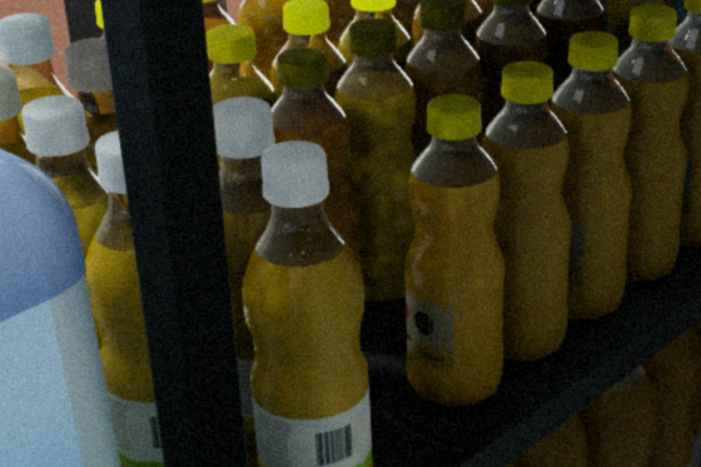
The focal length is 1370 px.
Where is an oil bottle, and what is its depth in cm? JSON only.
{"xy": [296, 269], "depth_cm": 67.2}
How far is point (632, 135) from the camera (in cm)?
94.5
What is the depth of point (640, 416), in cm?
109.1
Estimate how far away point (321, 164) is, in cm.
65.8
